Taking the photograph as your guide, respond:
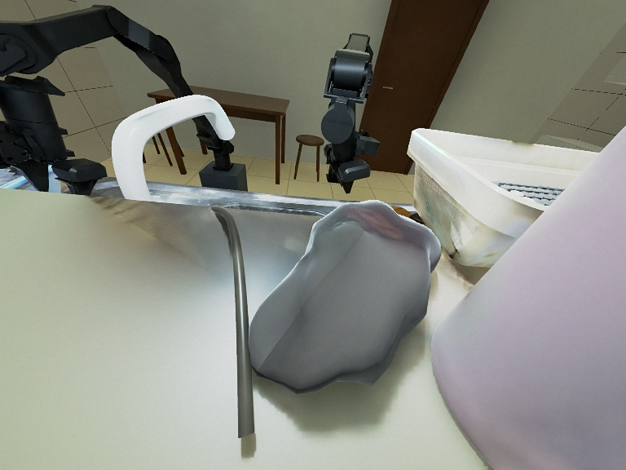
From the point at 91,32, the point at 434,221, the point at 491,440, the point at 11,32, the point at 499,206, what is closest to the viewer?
the point at 491,440

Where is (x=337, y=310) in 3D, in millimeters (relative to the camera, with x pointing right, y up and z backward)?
(7, -21, -55)

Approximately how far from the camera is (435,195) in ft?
0.385

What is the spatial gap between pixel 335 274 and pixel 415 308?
2.6 cm

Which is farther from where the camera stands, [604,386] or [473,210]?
[473,210]

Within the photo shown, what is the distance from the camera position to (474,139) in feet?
0.466

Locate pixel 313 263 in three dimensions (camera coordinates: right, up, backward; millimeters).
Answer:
(0, -11, -73)

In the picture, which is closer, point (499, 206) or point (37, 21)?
point (499, 206)

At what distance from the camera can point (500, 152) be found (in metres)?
0.148

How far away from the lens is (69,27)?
1.126ft

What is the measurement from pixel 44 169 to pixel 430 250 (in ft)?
2.370

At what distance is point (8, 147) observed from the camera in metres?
0.309

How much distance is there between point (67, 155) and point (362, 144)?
2.001ft

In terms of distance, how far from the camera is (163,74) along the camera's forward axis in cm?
50.4

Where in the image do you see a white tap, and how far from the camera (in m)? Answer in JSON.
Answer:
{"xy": [128, 148], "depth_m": 0.165}

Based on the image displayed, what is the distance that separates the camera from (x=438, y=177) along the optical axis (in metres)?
0.103

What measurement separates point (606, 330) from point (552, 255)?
1.4cm

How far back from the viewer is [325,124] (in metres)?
0.348
